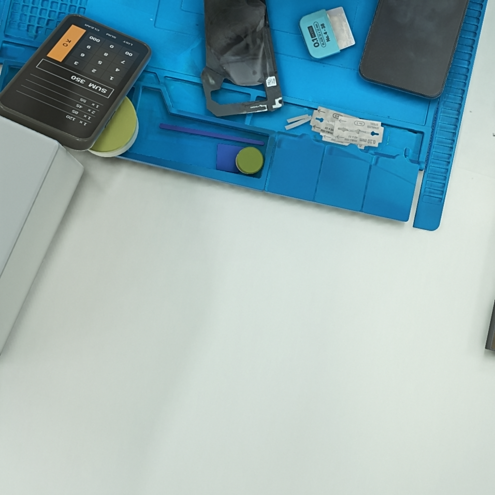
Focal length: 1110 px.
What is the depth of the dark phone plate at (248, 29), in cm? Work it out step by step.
Actual size ≈ 6.0 cm
Edges: (206, 61), (273, 49)
Apparent size = sqrt((273 - 206)^2 + (61 - 49)^2) = 68 px
Distance = focal length * actual size / apparent size = 1110 * 6.0 / 68 = 97.9 cm
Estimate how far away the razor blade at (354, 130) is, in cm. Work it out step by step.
Actual size ≈ 4.3 cm
Edges: (333, 127), (382, 135)
Apparent size = sqrt((382 - 333)^2 + (135 - 127)^2) = 50 px
Distance = focal length * actual size / apparent size = 1110 * 4.3 / 50 = 95.5 cm
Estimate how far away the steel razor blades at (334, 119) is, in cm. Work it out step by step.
Actual size ≈ 2.1 cm
Edges: (330, 135), (337, 111)
Apparent size = sqrt((337 - 330)^2 + (135 - 111)^2) = 25 px
Distance = focal length * actual size / apparent size = 1110 * 2.1 / 25 = 93.2 cm
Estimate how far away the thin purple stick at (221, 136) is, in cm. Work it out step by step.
Actual size ≈ 9.2 cm
Edges: (159, 125), (264, 144)
Apparent size = sqrt((264 - 159)^2 + (144 - 125)^2) = 107 px
Distance = focal length * actual size / apparent size = 1110 * 9.2 / 107 = 95.4 cm
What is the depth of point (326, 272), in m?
0.958
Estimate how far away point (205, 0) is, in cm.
92.8
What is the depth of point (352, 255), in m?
0.959
